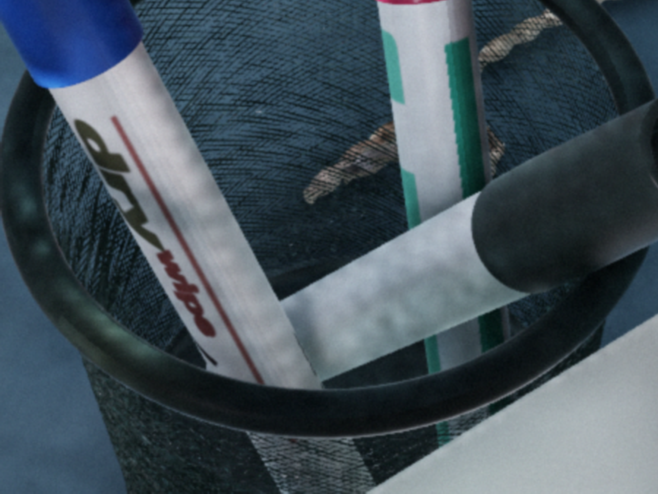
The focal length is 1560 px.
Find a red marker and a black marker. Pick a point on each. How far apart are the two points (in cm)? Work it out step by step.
Red marker: at (423, 127), depth ≈ 22.9 cm
Black marker: at (344, 319), depth ≈ 23.3 cm
Offset in the image plane ≈ 3.1 cm
Depth offset = 23.3 − 22.9 = 0.4 cm
Total distance = √(offset in the image plane² + depth offset²) = √(3.1² + 0.4²) = 3.1 cm
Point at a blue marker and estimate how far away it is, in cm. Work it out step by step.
Pixel: (230, 288)
Opposite edges: (147, 260), (232, 214)
Apparent size = √((232 − 147)² + (260 − 214)²) = 97 px
True size ≈ 1.4 cm
Depth = focal length × true size / apparent size = 1560 × 1.4 / 97 = 22.5 cm
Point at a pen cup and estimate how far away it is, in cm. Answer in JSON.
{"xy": [218, 414], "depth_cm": 18.2}
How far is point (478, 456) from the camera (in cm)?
13.6
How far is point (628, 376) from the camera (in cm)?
14.2
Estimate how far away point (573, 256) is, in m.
0.19
